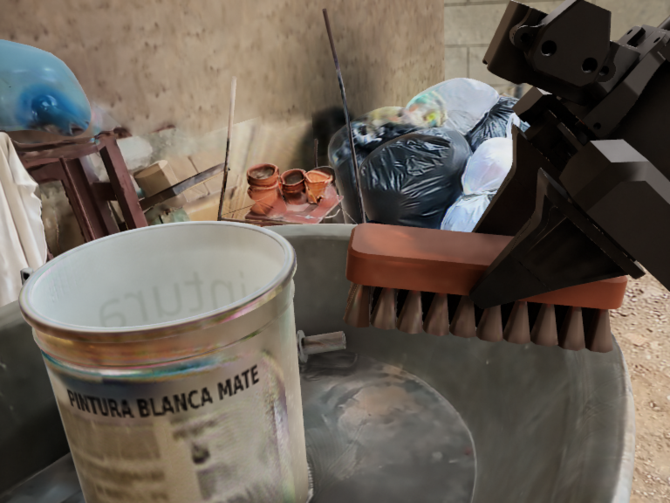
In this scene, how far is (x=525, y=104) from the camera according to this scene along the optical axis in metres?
0.385

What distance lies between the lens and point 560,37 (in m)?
0.267

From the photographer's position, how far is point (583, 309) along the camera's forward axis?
35.7 cm

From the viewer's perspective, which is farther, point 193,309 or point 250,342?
point 193,309

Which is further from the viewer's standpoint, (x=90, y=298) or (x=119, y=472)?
(x=90, y=298)

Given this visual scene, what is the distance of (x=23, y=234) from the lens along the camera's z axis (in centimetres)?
144.6

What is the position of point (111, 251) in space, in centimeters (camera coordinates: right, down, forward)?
(-16.9, 0.0, 50.1)

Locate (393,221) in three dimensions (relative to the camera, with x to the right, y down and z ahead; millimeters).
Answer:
(197, -102, 2255)

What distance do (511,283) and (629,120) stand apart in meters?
0.090

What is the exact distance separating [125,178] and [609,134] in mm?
1707

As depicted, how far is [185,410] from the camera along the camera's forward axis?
38.7 cm

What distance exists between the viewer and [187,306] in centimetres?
54.0

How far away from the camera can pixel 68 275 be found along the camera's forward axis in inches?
18.63

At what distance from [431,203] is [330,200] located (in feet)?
1.306

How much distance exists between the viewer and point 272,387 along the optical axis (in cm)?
42.2

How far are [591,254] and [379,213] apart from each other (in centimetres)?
198.9

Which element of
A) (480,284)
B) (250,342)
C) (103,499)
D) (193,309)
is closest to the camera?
(480,284)

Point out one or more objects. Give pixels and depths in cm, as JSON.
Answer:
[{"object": "white plastic bucket", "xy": [166, 373], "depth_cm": 37.5}, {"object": "clay pot", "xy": [290, 181], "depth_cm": 203.2}, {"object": "terracotta pots", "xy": [275, 205], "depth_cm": 191.6}]
